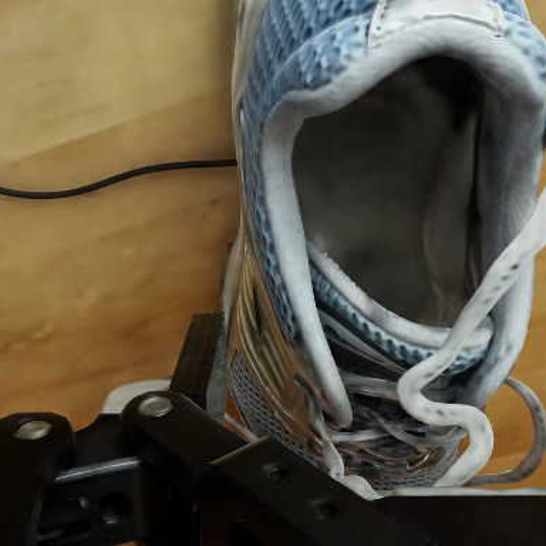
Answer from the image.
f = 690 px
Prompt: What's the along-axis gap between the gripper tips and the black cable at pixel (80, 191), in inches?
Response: Estimated 4.2 inches.

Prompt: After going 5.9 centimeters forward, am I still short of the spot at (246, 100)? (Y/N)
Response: N

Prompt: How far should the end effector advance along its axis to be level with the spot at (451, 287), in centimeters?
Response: Something like 6.5 centimeters.

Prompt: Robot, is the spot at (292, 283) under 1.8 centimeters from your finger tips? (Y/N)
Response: N

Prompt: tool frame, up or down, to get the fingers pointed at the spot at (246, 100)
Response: The gripper should go up.

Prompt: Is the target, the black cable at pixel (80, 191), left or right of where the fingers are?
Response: Pretty sure it's left.

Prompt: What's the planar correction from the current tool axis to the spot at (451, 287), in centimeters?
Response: Shift 2.8 centimeters right and 1.6 centimeters down.

